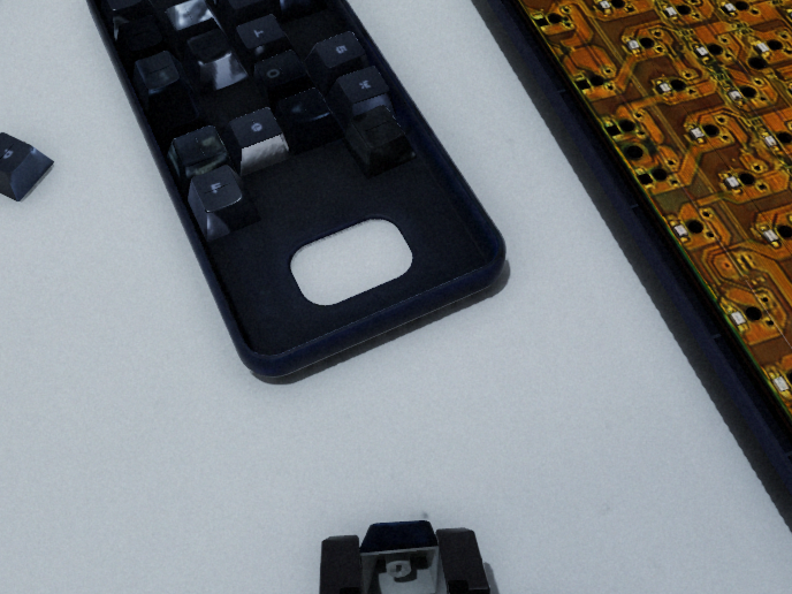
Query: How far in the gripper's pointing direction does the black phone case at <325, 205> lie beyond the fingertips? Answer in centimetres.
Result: About 9.7 centimetres, forward only.
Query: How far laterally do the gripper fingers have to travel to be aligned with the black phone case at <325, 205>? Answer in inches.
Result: Just about 0.6 inches left.
